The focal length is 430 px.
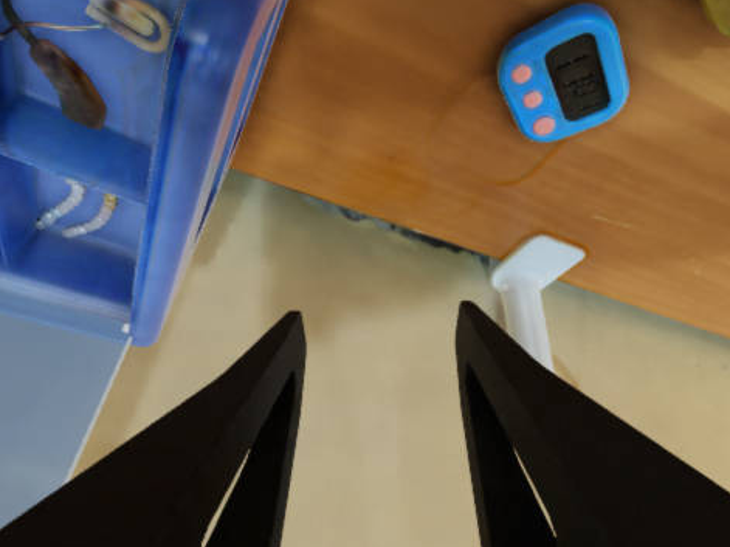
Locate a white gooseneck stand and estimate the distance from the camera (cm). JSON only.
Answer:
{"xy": [521, 309], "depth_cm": 36.8}

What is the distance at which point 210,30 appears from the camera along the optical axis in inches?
3.64

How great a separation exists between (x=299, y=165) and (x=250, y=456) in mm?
259

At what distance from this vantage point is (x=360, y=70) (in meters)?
0.259

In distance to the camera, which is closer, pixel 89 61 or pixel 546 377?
pixel 546 377

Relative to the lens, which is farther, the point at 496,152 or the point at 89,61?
the point at 496,152

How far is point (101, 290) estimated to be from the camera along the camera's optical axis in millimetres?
203

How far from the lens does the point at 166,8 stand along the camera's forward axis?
122 mm

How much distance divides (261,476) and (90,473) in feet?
0.141

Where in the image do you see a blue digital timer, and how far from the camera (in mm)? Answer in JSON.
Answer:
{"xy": [552, 62], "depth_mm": 229}

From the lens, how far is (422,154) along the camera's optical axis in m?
0.302

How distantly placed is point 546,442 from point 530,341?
0.317 metres

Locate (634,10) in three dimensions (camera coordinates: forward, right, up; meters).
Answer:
(0.216, 0.138, 0.134)

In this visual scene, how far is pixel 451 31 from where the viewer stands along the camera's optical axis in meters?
0.235

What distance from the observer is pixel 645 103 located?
0.255 meters

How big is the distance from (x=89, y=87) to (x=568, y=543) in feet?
0.560

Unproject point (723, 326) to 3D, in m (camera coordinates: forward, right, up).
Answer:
(0.440, 0.380, -0.056)

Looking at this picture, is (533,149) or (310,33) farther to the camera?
(533,149)

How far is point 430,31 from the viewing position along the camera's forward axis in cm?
23.6
